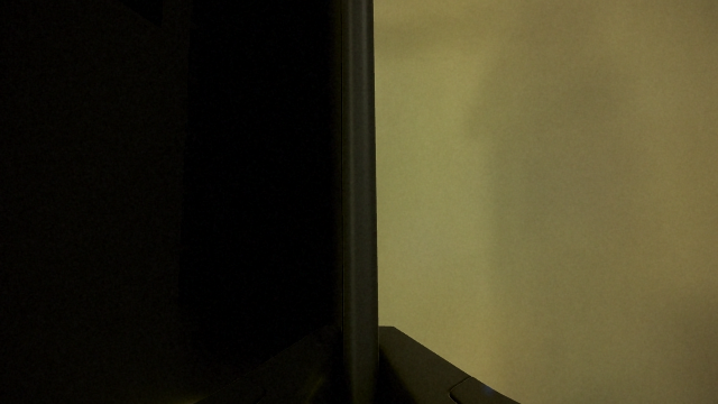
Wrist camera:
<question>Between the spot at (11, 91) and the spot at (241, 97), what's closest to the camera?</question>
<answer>The spot at (11, 91)</answer>
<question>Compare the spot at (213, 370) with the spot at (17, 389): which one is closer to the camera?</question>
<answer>The spot at (17, 389)</answer>
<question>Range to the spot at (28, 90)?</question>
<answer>Approximately 163 mm</answer>
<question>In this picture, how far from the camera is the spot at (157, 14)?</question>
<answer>Approximately 212 mm</answer>
